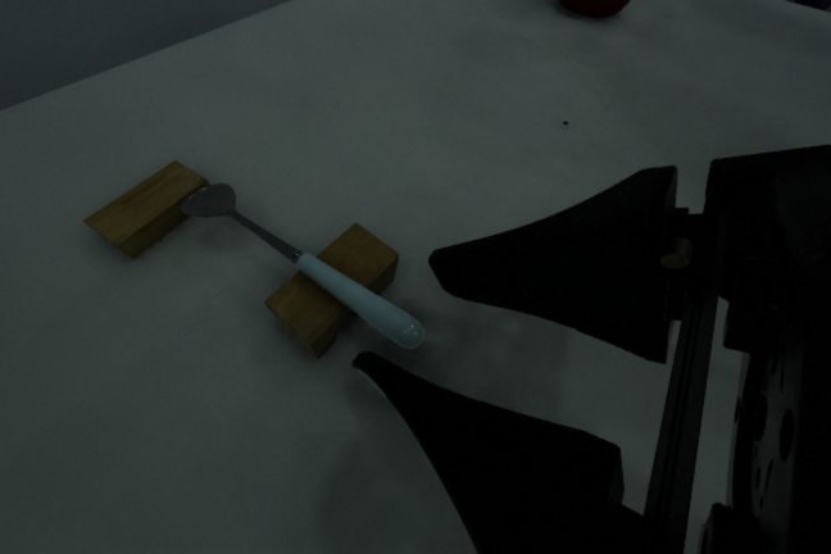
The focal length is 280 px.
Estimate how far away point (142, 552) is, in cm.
10.5
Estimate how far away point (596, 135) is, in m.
0.236
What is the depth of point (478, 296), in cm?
11.4
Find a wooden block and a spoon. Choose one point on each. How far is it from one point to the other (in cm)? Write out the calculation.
Wooden block: pixel (155, 207), depth ≈ 16.1 cm
Spoon: pixel (345, 291), depth ≈ 11.6 cm
Gap across the image ≈ 12.1 cm
Depth gap = 16.1 - 11.6 = 4.5 cm
Distance = √(gap across the image² + depth gap²) = √(12.1² + 4.5²) = 12.9 cm
